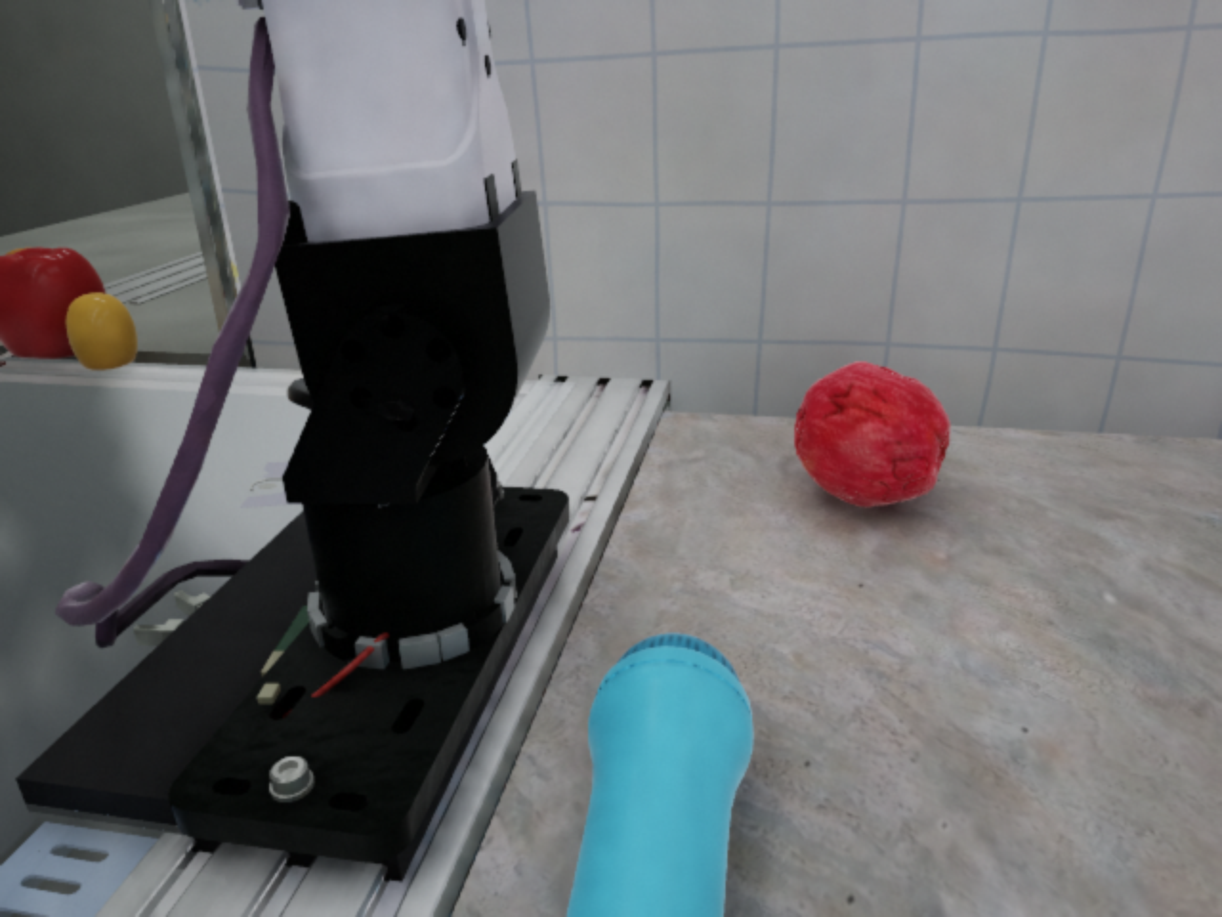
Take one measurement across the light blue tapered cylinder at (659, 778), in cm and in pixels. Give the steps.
Actual span ≈ 3.8 cm
Edge pixels: (592, 771), (736, 787)
Span in pixels = √((736 - 592)² + (787 - 771)²) = 145 px
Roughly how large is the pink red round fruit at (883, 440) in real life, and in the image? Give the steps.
Actual span ≈ 7.0 cm
Edge pixels: (798, 412), (943, 460)
Span in pixels = √((943 - 798)² + (460 - 412)²) = 153 px
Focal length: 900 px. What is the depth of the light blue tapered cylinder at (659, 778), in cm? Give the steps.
Distance = focal length · actual span / span in pixels = 900 · 3.8 / 145 = 23.6 cm
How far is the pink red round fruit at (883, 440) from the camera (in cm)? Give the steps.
Distance = focal length · actual span / span in pixels = 900 · 7.0 / 153 = 41.2 cm
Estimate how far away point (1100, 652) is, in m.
0.324
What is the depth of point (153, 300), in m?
0.852
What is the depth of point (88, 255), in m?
1.067
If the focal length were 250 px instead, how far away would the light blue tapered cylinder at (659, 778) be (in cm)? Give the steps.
Distance = focal length · actual span / span in pixels = 250 · 3.8 / 145 = 6.6 cm
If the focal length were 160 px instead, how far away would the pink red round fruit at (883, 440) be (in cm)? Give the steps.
Distance = focal length · actual span / span in pixels = 160 · 7.0 / 153 = 7.3 cm
